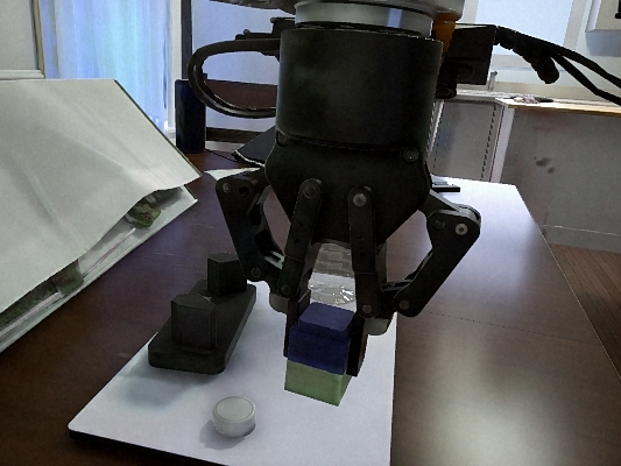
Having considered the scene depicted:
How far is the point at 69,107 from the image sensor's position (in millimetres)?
608

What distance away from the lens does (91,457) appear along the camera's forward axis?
0.291m

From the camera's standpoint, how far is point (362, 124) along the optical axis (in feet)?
0.681

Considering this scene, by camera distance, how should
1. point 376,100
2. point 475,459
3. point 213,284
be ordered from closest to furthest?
point 376,100, point 475,459, point 213,284

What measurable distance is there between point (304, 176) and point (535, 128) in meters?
1.817

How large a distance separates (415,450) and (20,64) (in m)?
1.830

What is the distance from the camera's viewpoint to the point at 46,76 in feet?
5.633

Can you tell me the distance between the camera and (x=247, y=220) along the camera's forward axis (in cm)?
26.5

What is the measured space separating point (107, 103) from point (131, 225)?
0.206 metres

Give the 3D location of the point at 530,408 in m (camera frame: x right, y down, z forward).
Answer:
(0.163, 0.130, 0.373)

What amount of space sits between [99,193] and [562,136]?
174.5 centimetres

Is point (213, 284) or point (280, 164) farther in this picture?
point (213, 284)

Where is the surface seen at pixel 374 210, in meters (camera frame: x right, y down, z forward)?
(0.031, -0.011, 0.239)

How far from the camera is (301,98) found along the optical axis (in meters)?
0.215

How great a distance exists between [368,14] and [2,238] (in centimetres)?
36.1

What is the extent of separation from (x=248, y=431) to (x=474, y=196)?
2.730ft

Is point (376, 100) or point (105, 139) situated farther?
point (105, 139)

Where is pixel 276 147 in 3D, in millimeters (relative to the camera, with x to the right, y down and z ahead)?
(-17, -43, 249)

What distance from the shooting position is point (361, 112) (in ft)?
0.676

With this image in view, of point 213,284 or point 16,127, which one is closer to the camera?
point 213,284

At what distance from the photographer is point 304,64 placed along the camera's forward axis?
210 mm

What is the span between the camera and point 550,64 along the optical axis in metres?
0.327

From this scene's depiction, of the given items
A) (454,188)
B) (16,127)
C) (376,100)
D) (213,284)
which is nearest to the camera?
(376,100)
